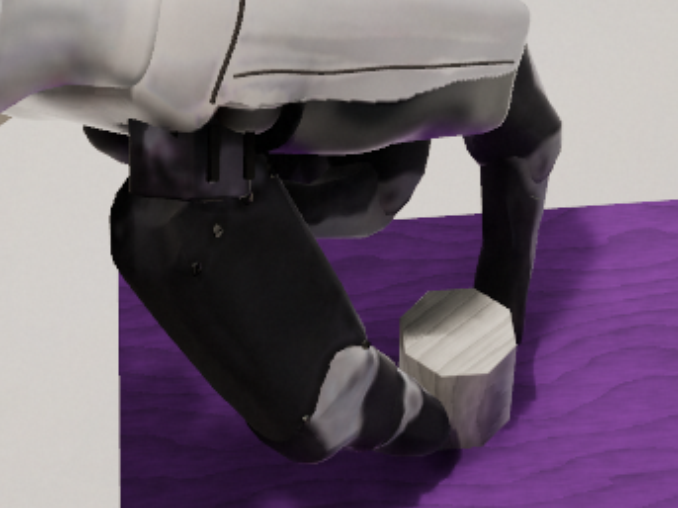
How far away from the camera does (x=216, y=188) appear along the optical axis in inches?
11.26

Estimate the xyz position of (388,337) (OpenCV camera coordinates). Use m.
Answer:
(0.011, 0.018, 0.394)

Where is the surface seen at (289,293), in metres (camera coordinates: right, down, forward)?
(-0.008, 0.007, 0.307)

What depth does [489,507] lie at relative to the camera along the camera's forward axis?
1.197 ft

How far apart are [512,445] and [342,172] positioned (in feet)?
0.226

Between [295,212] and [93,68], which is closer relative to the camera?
[93,68]

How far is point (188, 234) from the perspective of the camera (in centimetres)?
28.4

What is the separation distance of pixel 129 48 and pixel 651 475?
155mm

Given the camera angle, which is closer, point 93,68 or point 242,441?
point 93,68

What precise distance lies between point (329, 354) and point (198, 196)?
0.049m

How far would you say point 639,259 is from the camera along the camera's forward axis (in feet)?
1.337

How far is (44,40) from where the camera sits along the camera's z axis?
0.257 metres

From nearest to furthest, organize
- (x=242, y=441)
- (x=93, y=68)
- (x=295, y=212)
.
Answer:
(x=93, y=68) < (x=295, y=212) < (x=242, y=441)

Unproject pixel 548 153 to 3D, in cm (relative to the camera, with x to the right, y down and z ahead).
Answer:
(4.1, -2.0, 36.3)

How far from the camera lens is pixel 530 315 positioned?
1.304 feet

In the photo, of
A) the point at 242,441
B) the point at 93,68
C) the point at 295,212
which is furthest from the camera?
the point at 242,441

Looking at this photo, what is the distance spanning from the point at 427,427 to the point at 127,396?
0.227 ft

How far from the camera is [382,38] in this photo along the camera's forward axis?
296 mm

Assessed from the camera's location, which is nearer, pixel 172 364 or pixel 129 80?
pixel 129 80

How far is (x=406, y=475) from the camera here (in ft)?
1.214

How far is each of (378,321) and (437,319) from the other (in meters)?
0.033

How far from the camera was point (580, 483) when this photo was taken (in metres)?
0.368
